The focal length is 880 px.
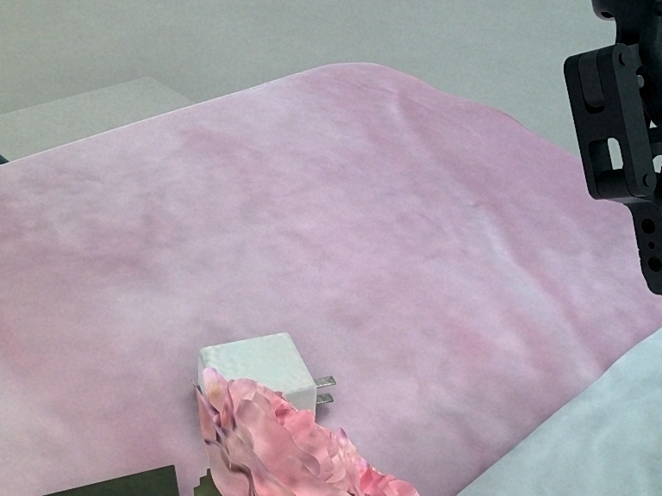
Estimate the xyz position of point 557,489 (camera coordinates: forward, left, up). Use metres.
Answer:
(0.444, -0.115, -0.122)

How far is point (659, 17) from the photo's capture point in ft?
1.142

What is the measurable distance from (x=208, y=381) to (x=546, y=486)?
8.61 inches

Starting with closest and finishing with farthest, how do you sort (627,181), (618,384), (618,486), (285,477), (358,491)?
(285,477), (358,491), (627,181), (618,486), (618,384)

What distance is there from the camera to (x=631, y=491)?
44.5cm

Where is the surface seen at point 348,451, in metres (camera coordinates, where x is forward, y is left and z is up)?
(0.335, -0.007, -0.078)

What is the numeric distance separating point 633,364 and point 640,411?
40 mm

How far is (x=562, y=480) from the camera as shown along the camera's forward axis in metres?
0.448

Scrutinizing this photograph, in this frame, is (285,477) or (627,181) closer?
(285,477)

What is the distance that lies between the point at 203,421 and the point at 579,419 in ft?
0.873

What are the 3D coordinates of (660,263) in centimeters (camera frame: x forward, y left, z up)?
(36.3, -13.7, -0.7)

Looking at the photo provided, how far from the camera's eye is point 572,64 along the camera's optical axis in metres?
0.346

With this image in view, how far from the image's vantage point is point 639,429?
1.575ft

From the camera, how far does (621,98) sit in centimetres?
33.2

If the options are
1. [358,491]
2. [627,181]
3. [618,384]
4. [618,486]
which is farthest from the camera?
[618,384]

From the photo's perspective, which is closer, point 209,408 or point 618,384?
point 209,408

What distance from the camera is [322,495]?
0.279m

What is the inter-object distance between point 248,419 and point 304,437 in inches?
0.77

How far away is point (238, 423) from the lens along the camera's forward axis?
0.927 feet

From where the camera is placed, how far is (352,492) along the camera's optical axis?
11.71 inches

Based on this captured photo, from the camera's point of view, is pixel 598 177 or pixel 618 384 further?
pixel 618 384

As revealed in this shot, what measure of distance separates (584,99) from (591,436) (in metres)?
0.210

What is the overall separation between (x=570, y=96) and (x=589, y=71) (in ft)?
0.045
